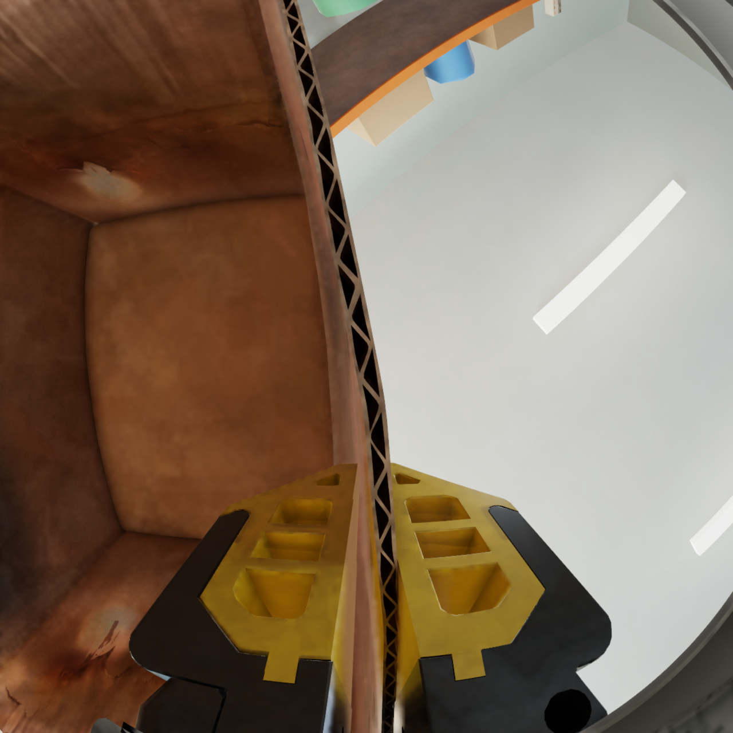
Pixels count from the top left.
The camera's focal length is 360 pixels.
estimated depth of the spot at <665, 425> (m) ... 1.2
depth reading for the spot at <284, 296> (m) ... 0.4
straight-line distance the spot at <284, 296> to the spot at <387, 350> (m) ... 1.4
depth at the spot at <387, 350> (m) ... 1.8
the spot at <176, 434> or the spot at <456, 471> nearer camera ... spot at <176, 434>
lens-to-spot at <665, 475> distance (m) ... 1.2
